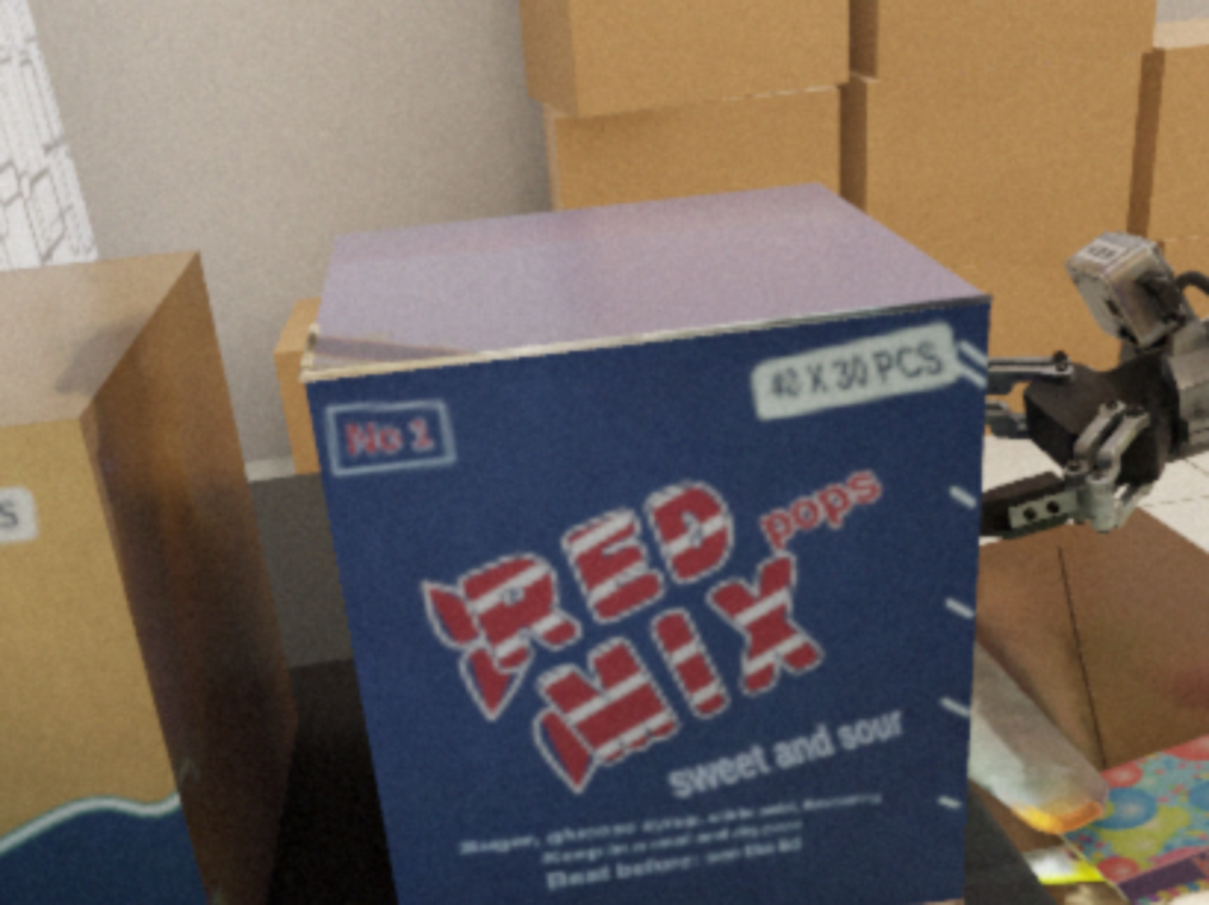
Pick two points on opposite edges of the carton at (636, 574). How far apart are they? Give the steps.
Actual span ≈ 23.8 cm
Opposite edges: (345, 616), (978, 525)
Span in the image = sqrt((978 - 345)^2 + (616 - 525)^2) = 640 px
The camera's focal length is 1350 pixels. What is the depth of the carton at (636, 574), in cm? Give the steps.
Depth = focal length * actual span / span in the image = 1350 * 23.8 / 640 = 50.2 cm
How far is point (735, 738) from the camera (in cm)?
53.6
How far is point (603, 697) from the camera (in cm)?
52.2
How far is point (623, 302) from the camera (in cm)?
50.5
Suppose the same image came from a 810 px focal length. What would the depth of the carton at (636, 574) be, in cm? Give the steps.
Depth = focal length * actual span / span in the image = 810 * 23.8 / 640 = 30.1 cm
